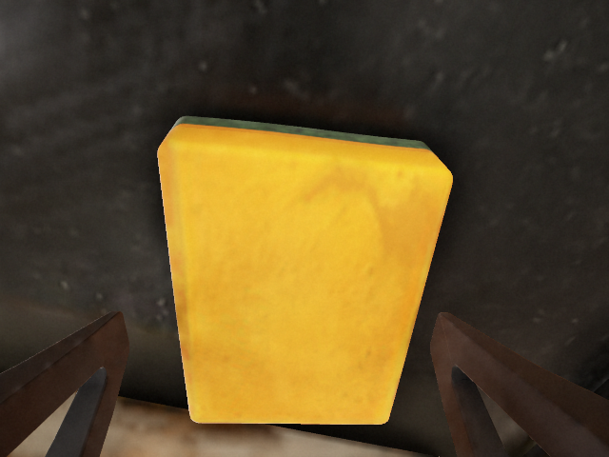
Judging by depth only, is pixel 578,307 nearer to the viewer than pixel 102,160?
Answer: No.
Judging by depth only, is pixel 466,328 nearer to the viewer than pixel 176,365?
Answer: Yes.
Judging by depth only, is pixel 182,40 nearer to the viewer than pixel 130,198?
Answer: Yes.
Measure pixel 102,160 to pixel 578,307, straight line. Answer in metres.
Answer: 0.170 m.
From where this photo was taken, how far away is pixel 523,136, in metres?
Answer: 0.114 m.
Estimate the true distance between pixel 523,136 and pixel 176,365. Answer in metres.
Answer: 0.145 m.
